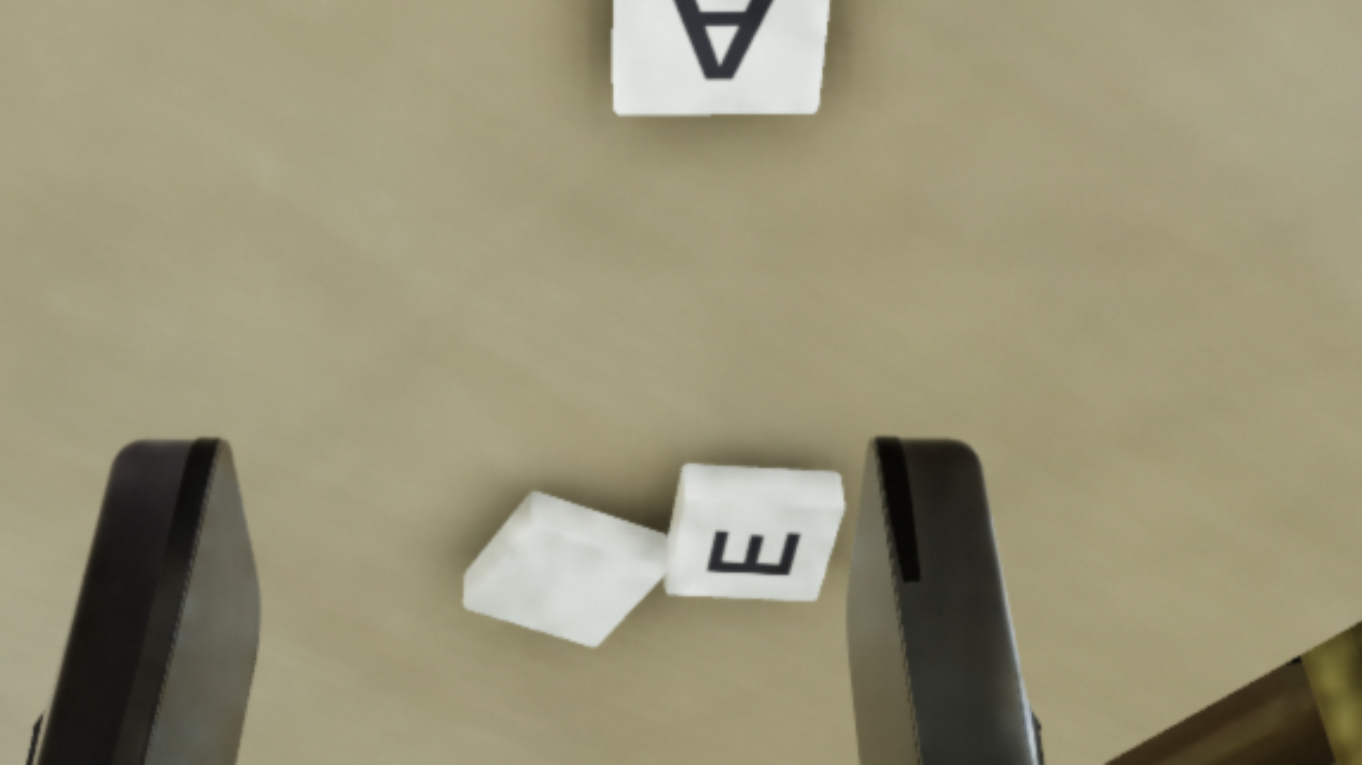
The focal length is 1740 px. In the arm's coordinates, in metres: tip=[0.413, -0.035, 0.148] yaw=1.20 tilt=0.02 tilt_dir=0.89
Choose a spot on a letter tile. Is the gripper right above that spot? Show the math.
Letter tile: at (747, 32)
Going straight down, the gripper lands at: (573, 76)
Error right in the image ≈ 0.016 m
Error up in the image ≈ 0.009 m
Image right, in the arm's axes = (cos(yaw), sin(yaw)) = (cos(1.20), sin(1.20)) = (0.362, 0.932)
Image up, in the arm's axes = (-sin(yaw), cos(yaw)) = (-0.932, 0.362)
Move = error right * image right + error up * image up = 0.016 * (0.362, 0.932) + 0.009 * (-0.932, 0.362) = (-0.003, 0.018) m
Goal = tip + move = (0.413, -0.035) + (-0.003, 0.018) = (0.410, -0.017) m
Length of the move = sqrt((-0.003)^2 + 0.018^2) = 0.018 m
Lined up (within 0.02 m)? 0.018 < 0.02, so yes
